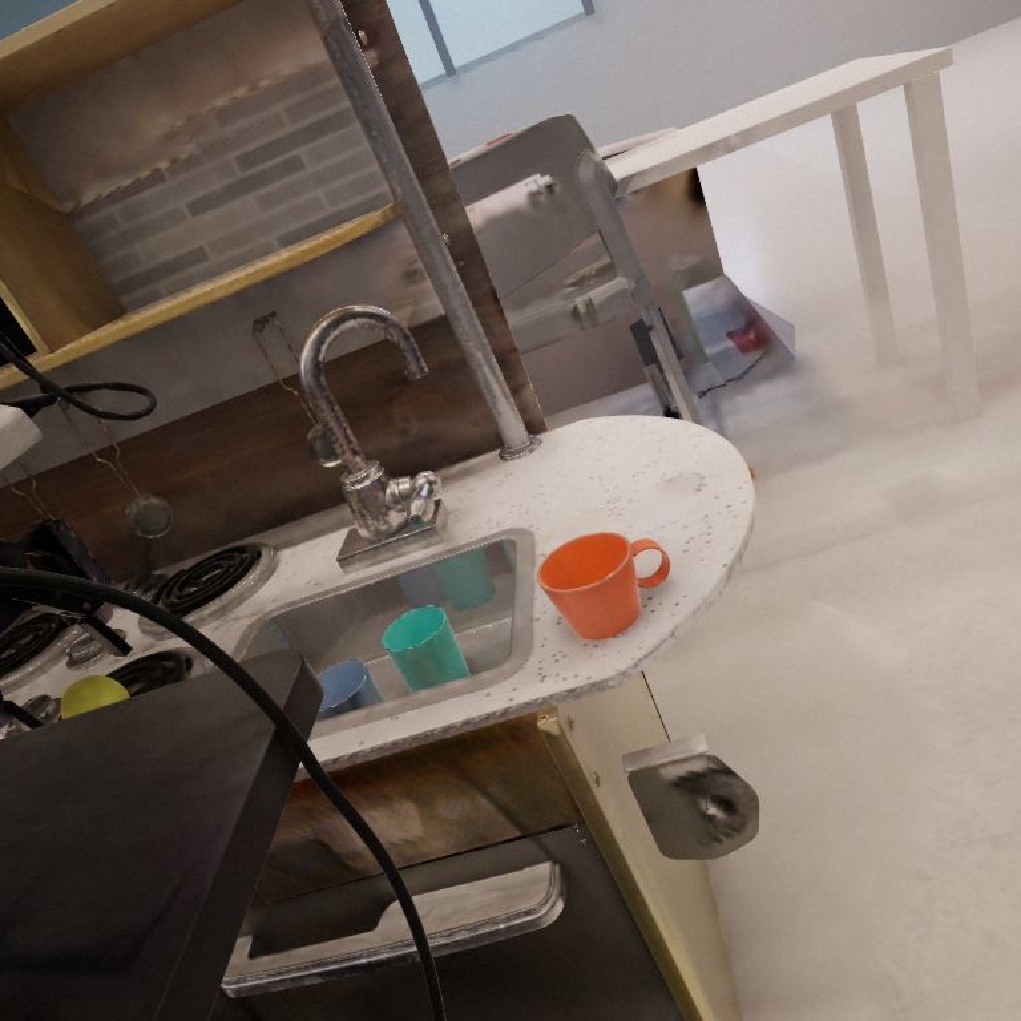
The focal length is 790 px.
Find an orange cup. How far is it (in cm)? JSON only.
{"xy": [585, 565], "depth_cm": 48.9}
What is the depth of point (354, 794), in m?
0.472
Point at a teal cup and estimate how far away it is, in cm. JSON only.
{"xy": [407, 637], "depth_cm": 57.5}
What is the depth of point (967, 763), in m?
0.937
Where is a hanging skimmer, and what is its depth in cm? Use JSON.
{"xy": [154, 521], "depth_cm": 75.6}
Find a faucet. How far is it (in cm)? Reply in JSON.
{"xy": [402, 337], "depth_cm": 63.3}
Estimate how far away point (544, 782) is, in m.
0.468
